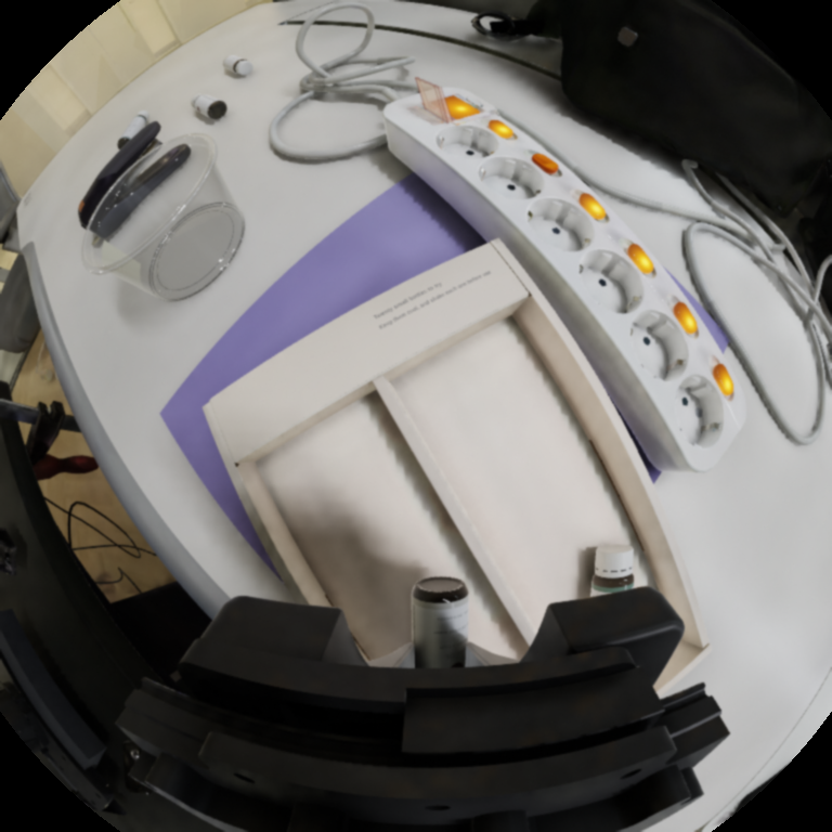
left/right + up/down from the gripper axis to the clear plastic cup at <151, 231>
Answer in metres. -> In the gripper frame, pointing the fingers straight at the clear plastic cup at <151, 231> calls for a shift of 0.232m to the left and 0.233m up.
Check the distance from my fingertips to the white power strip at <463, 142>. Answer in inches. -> My estimate: 11.8in.
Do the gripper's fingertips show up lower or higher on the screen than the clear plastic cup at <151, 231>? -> The gripper's fingertips are lower in the 2D image.
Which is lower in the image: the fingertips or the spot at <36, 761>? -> The spot at <36, 761> is lower in the image.
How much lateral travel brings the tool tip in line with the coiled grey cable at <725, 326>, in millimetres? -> Roughly 217mm to the right for the coiled grey cable at <725, 326>.
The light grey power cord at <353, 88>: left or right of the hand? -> My answer: left.
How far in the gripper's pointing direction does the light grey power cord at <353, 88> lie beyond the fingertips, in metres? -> 0.177m along the approach axis.
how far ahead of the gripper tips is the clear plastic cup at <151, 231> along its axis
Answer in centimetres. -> 11.7cm forward.
